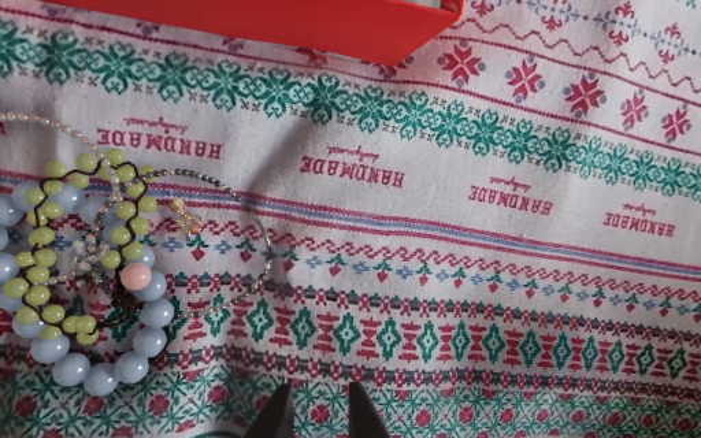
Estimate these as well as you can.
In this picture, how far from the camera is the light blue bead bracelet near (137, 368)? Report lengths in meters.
0.150 m, roughly.
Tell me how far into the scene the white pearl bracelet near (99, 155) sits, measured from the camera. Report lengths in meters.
It's roughly 0.141 m from the lens.
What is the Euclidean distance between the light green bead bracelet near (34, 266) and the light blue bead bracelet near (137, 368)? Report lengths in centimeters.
approx 5.2 cm
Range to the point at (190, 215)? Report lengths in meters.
Its depth is about 0.160 m.
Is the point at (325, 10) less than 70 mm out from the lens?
no
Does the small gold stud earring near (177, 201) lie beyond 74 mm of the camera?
yes
